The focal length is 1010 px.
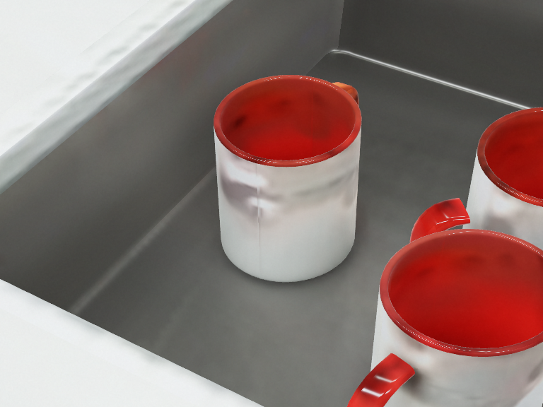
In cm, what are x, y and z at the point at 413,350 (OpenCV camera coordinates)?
(6.4, 6.7, 45.8)

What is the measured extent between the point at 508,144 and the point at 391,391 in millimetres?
200

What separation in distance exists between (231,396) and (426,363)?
0.421ft

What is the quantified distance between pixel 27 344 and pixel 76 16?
233mm

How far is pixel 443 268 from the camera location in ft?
1.70

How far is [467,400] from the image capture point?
0.47 metres

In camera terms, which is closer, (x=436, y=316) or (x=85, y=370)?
(x=85, y=370)

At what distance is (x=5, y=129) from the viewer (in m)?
0.48

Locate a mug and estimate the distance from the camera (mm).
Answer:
(316, 136), 631 mm

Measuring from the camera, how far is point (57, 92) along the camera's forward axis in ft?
1.64

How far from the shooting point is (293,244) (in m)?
0.59

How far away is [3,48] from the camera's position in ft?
1.74

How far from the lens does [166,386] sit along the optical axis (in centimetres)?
36.5

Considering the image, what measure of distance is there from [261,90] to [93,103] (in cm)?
12.5

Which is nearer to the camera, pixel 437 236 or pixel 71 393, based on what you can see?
pixel 71 393

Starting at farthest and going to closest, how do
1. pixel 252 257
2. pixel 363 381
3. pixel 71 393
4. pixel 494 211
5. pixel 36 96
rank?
pixel 252 257
pixel 494 211
pixel 36 96
pixel 363 381
pixel 71 393

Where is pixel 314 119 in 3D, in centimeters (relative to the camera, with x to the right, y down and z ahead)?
(2.6, -5.2, 62.3)

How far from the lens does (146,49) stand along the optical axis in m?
0.54
